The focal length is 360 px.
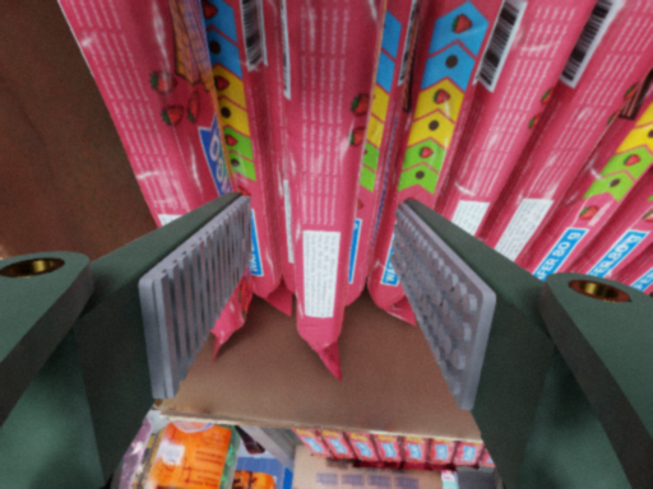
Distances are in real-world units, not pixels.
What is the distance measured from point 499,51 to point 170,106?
0.117 m

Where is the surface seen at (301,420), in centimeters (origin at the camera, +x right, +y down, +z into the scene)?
(-1.4, 10.3, 21.0)

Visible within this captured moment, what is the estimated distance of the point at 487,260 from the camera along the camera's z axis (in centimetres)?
6.4

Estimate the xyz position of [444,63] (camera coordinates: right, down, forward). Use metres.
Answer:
(0.043, -0.067, 0.132)

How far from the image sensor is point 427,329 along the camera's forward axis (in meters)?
0.076

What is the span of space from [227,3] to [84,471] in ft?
0.449

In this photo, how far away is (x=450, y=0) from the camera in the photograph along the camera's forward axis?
0.385 ft

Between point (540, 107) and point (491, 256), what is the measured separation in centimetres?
10.8

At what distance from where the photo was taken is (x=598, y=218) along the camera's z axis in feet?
0.589

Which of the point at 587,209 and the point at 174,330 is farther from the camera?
the point at 587,209

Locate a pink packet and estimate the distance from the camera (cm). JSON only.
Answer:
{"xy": [337, 141], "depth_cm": 11.3}

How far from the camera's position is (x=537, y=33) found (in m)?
0.123

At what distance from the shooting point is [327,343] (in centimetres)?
21.5

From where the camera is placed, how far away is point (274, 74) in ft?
0.460

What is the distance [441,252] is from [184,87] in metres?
0.093

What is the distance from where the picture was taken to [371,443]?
1.936 feet

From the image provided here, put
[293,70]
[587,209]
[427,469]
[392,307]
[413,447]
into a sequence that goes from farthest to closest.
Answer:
[427,469] > [413,447] > [392,307] > [587,209] > [293,70]
